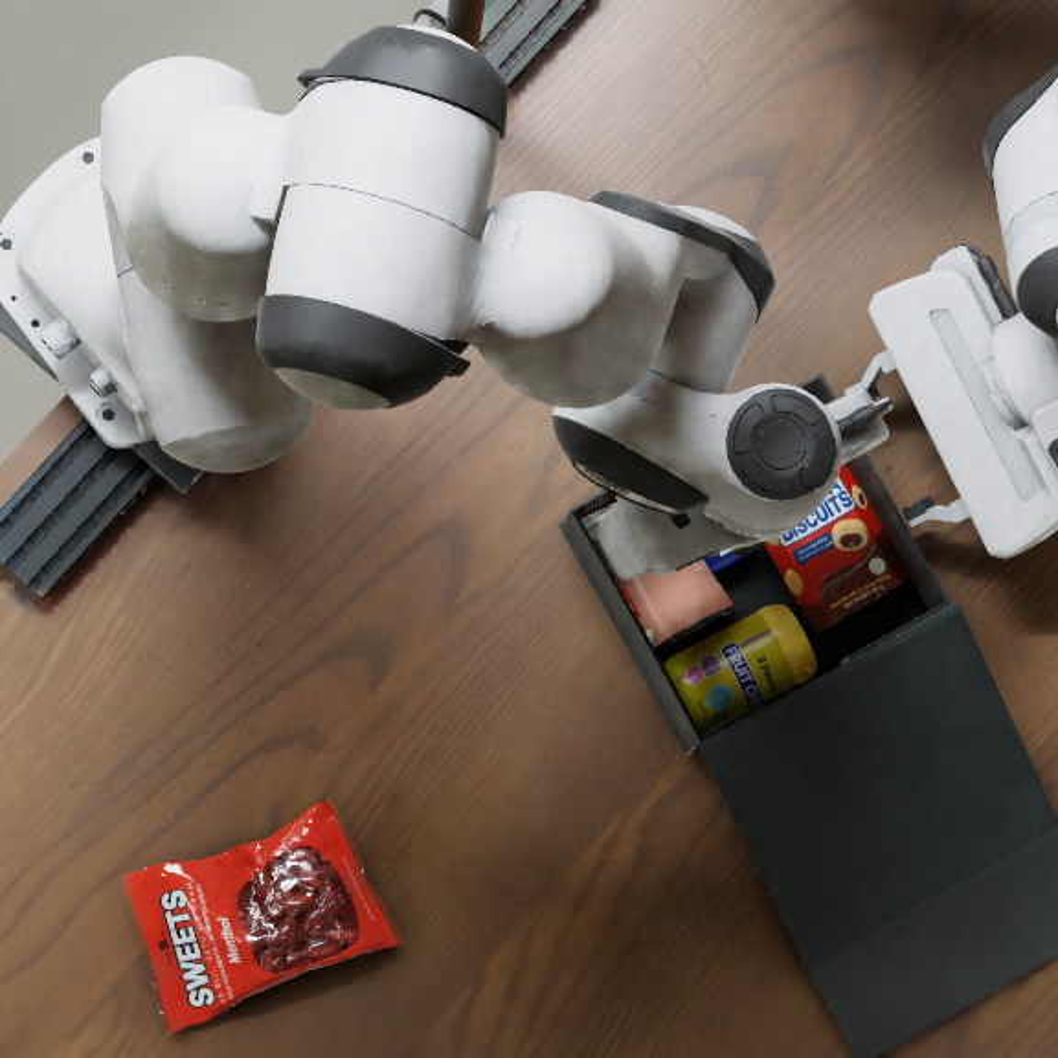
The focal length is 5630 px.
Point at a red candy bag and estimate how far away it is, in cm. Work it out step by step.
Pixel: (201, 913)
Edge pixels: (145, 955), (364, 874)
Size in pixels = √((364 - 145)² + (955 - 874)²) = 233 px
Real size ≈ 15.5 cm
Distance from the camera = focal length × real size / size in pixels = 5630 × 15.5 / 233 = 374.5 cm
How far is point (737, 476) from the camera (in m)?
3.450
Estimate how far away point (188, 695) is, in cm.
379.7
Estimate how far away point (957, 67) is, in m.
3.919
